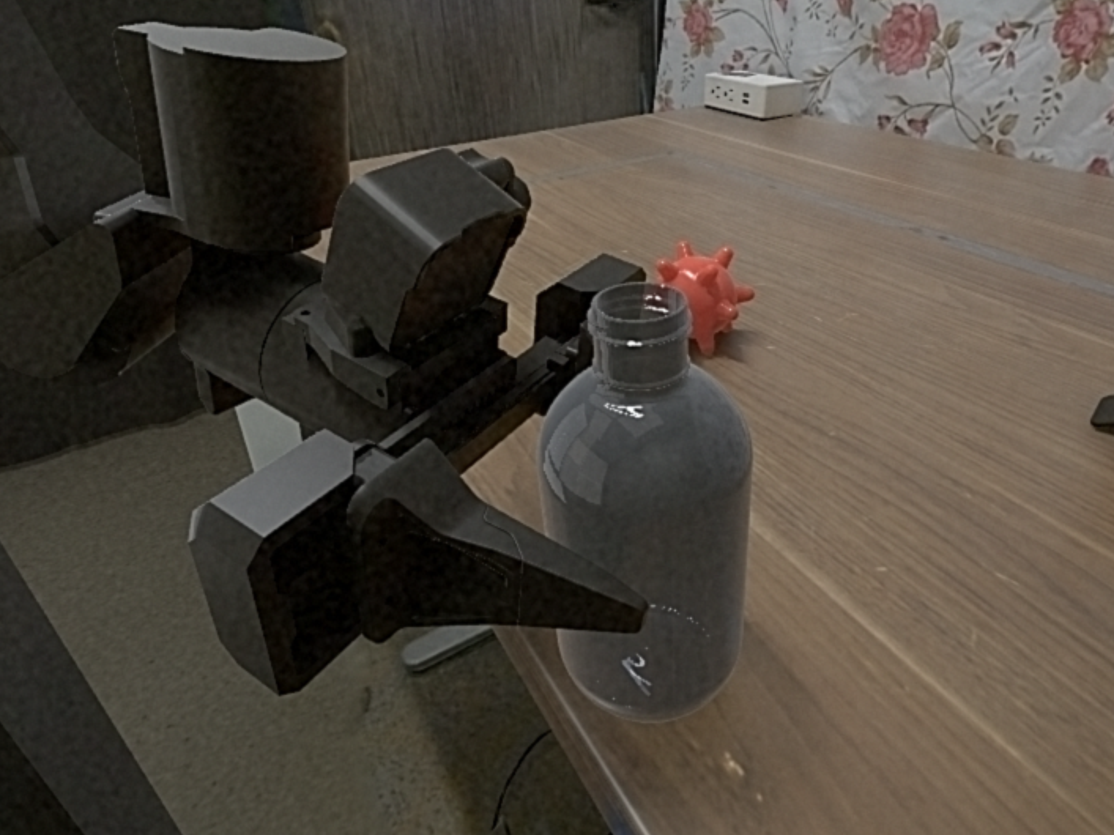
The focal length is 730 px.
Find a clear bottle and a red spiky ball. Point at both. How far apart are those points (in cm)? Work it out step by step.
Clear bottle: at (646, 468), depth ≈ 18.2 cm
Red spiky ball: at (698, 279), depth ≈ 42.8 cm
Offset in the image plane ≈ 8.8 cm
Depth offset = 42.8 - 18.2 = 24.6 cm
Total distance = √(offset in the image plane² + depth offset²) = √(8.8² + 24.6²) = 26.1 cm
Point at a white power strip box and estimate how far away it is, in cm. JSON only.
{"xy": [752, 87], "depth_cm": 101.7}
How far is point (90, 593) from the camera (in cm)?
147.6
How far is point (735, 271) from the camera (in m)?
0.558
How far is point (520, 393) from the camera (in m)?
0.259
